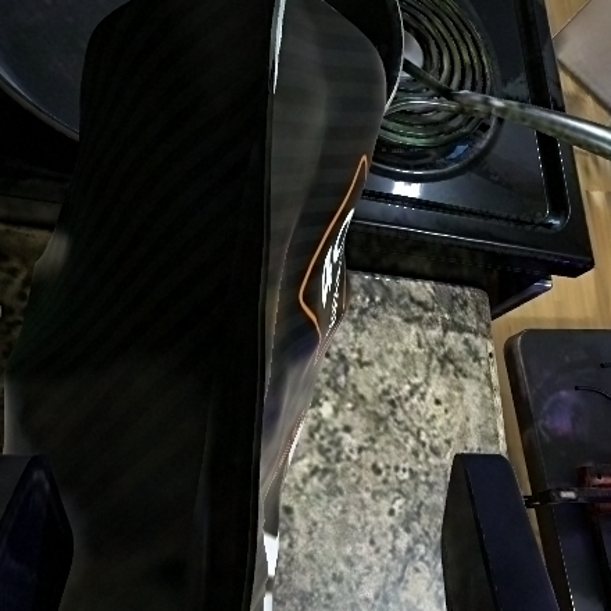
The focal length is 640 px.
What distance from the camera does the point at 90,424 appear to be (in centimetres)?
12.8

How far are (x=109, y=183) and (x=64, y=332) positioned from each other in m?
0.04

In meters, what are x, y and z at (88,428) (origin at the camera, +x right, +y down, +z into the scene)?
(-0.043, 0.025, 0.128)

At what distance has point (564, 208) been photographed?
490mm

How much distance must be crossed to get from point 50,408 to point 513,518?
102 millimetres

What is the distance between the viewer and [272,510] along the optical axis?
0.26 m

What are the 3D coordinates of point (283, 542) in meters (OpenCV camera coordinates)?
(-0.013, 0.144, 0.389)

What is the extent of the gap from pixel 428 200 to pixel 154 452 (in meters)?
0.37

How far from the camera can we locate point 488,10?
55.2cm

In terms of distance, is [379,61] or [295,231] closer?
[295,231]

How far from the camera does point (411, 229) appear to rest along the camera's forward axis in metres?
0.43

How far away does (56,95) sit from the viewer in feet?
1.19

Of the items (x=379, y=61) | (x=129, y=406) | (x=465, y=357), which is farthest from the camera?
(x=465, y=357)

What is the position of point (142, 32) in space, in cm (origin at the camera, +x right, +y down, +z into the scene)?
(-4.2, -7.0, 16.6)

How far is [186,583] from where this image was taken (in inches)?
3.76

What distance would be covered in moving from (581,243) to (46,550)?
471mm

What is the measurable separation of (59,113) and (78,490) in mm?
292

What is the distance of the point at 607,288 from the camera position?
1.86 meters

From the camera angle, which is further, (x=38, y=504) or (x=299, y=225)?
(x=299, y=225)

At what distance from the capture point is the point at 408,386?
17.96 inches

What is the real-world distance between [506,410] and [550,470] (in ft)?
3.36

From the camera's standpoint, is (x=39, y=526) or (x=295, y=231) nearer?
(x=39, y=526)

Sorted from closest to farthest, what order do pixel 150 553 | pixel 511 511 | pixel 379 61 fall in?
pixel 511 511
pixel 150 553
pixel 379 61
